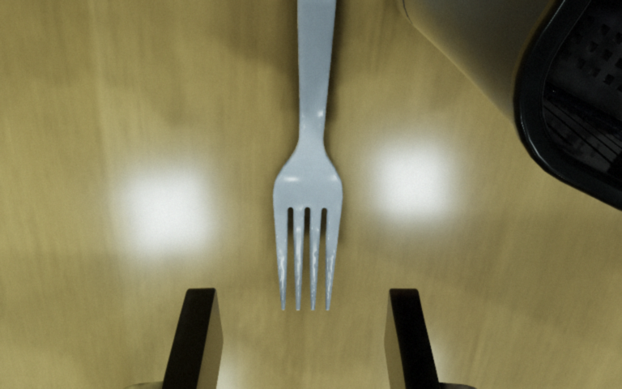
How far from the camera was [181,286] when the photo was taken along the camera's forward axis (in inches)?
8.83

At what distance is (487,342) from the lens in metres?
0.24

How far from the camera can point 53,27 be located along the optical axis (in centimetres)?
17.5

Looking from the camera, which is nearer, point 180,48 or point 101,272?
point 180,48

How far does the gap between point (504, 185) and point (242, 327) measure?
0.12 metres

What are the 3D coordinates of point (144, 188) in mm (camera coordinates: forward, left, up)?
(203, 60, 2)

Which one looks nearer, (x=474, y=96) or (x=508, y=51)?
(x=508, y=51)

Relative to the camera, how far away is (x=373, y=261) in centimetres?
22.0

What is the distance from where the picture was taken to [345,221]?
211mm

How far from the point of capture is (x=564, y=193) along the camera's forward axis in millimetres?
207

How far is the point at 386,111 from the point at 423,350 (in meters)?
0.09

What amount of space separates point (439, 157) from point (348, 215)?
0.04 meters

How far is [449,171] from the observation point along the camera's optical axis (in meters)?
0.20

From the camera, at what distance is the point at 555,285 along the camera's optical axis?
0.23 metres

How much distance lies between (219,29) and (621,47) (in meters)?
0.12

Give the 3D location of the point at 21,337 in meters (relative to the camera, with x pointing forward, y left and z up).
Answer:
(0.235, 0.122, -0.060)
